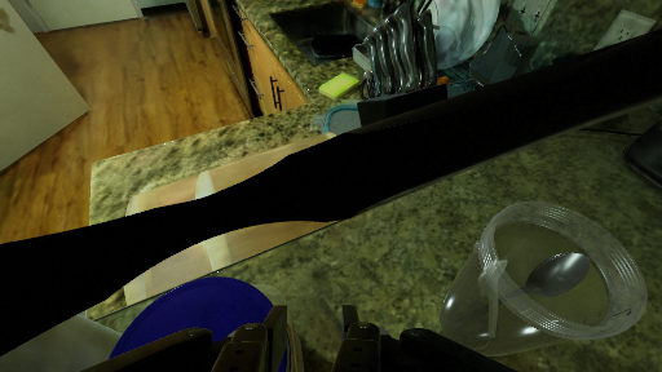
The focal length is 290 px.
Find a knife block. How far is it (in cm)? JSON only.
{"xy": [410, 41], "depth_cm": 48.0}
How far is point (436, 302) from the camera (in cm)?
37.2
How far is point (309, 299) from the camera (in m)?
0.374
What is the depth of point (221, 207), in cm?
1.7
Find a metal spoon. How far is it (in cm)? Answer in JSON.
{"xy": [539, 280], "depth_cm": 24.6}
